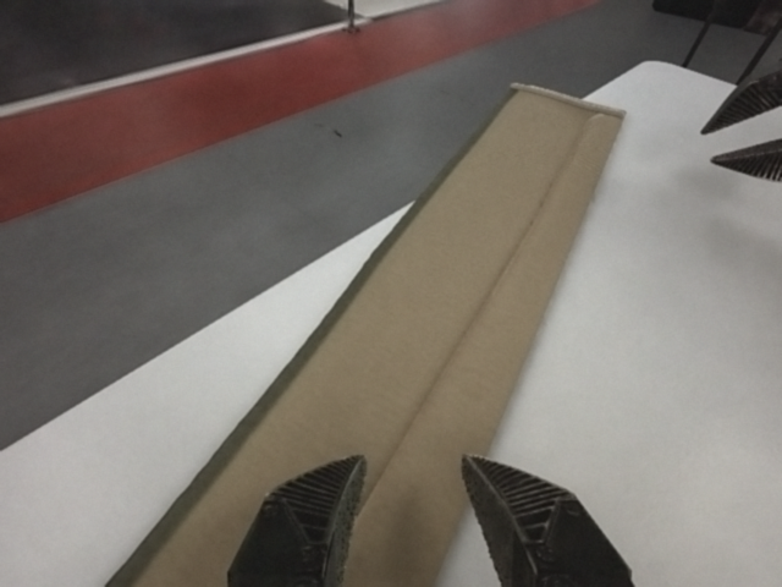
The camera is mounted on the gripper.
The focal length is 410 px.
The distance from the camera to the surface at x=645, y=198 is 39.3 cm.
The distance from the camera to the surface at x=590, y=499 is 21.1 cm.
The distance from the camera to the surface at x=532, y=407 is 24.2 cm.
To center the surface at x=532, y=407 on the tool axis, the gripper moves 7.3 cm to the right and 0.4 cm up.
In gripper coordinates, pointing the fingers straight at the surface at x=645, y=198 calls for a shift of 23.5 cm to the right and 14.9 cm up.
